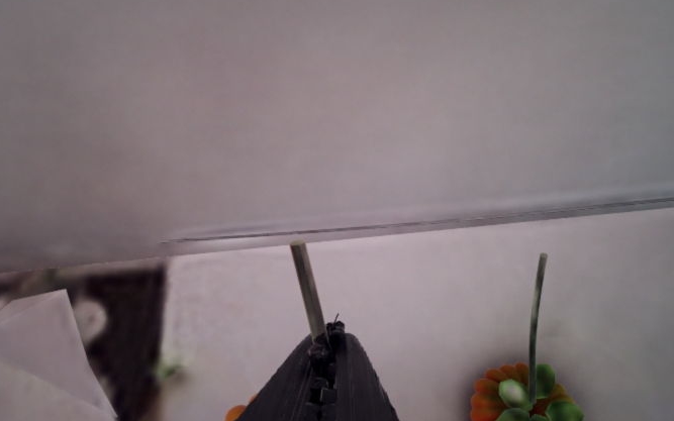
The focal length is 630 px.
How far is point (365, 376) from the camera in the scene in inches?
3.02

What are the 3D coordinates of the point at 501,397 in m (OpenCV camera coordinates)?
(0.050, 0.057, 0.190)

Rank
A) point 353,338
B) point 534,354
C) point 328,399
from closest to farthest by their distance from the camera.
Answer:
point 328,399 < point 353,338 < point 534,354

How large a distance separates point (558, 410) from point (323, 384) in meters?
0.14

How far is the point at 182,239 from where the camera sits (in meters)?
0.24

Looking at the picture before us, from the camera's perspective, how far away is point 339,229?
0.24m

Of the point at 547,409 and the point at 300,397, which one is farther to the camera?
the point at 547,409

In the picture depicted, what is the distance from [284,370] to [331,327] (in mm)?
14

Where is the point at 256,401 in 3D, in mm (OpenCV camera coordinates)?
(-9, 21, 69)

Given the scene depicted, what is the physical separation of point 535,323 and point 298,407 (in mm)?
121

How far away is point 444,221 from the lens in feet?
0.79

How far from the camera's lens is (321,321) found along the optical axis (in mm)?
84

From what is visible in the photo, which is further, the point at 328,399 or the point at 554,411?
the point at 554,411

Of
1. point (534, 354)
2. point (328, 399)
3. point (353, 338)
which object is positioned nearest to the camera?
point (328, 399)

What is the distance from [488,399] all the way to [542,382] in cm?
1.7

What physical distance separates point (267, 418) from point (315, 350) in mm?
15

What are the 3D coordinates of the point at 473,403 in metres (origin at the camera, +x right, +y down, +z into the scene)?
(0.043, 0.061, 0.199)

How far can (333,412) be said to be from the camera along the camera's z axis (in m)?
0.07

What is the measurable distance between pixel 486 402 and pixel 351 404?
13.7cm

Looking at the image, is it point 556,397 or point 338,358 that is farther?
point 556,397

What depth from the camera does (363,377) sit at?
0.08 meters

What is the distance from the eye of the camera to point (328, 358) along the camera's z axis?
3.19 inches

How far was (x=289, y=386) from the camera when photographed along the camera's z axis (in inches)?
2.87
